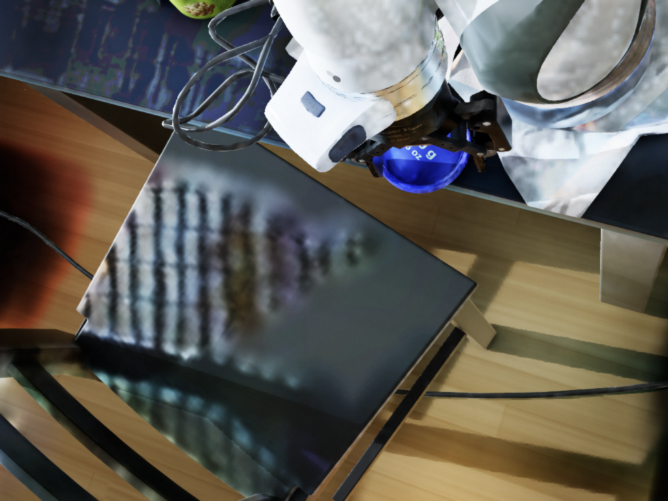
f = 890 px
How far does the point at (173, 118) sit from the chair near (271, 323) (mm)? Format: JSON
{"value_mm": 485}
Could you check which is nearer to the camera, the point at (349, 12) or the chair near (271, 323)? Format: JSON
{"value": "point at (349, 12)"}
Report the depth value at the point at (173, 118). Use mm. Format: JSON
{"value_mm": 678}
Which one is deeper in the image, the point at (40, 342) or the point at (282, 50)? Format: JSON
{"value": "point at (40, 342)"}
